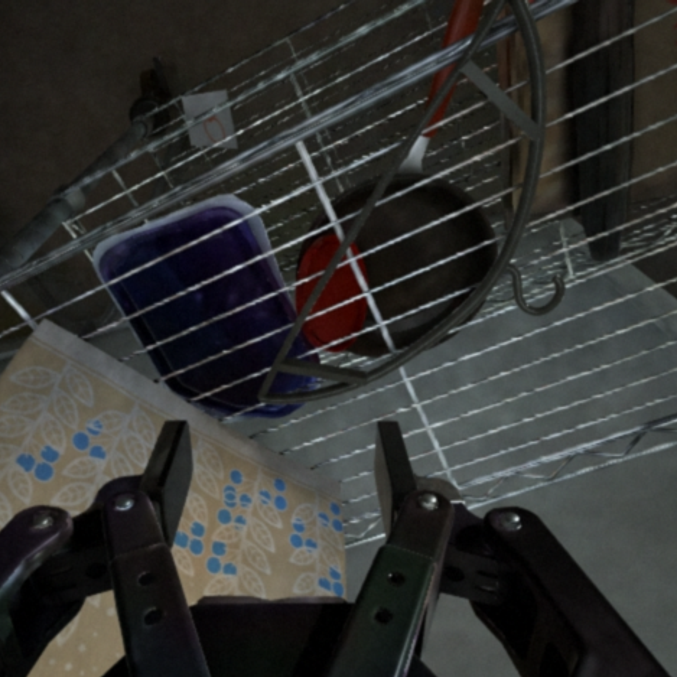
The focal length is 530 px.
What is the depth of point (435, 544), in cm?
11.6
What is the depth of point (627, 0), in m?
0.49
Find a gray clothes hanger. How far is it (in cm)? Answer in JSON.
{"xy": [466, 65], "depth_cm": 29.4}
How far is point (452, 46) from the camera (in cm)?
32.2
